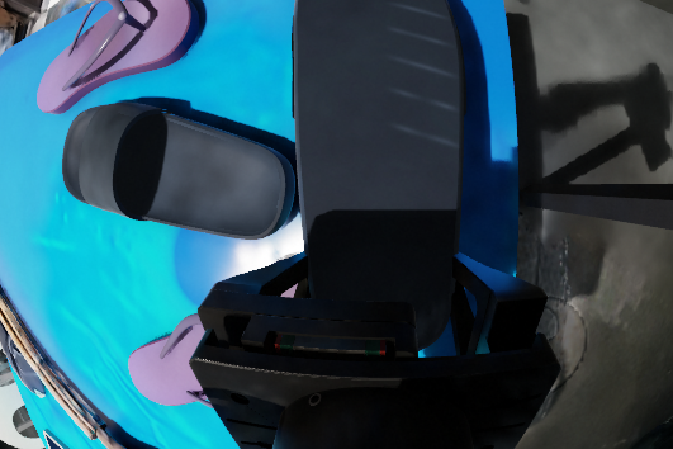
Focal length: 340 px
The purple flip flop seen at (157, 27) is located 281 mm from the end effector's fingertips.
